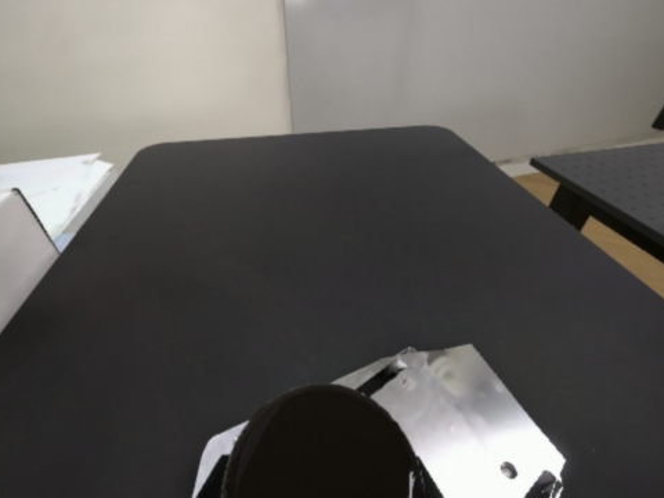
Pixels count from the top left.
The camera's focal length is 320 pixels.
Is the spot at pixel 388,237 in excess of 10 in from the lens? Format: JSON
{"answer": true}

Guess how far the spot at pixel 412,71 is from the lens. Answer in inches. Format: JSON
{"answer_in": 59.0}

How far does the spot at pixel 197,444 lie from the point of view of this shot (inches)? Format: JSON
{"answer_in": 9.6}

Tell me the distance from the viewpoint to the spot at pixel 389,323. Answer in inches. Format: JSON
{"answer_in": 13.1}

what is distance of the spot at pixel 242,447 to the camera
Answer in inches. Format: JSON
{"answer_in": 4.1}

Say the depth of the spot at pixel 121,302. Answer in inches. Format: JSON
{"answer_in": 13.8}

